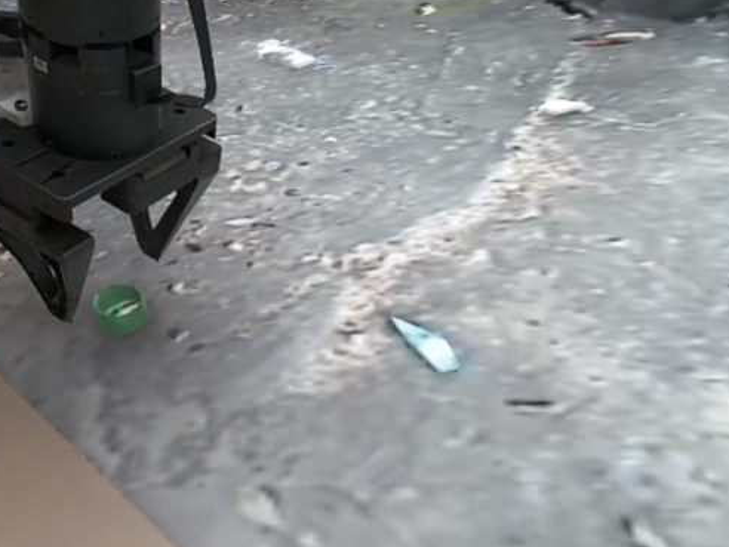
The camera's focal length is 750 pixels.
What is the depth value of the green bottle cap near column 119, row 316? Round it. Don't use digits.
Forty-one centimetres
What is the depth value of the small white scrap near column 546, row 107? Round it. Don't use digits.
Sixty-four centimetres
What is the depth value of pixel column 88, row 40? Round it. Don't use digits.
Thirty centimetres
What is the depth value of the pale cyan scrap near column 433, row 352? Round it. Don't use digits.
Thirty-nine centimetres
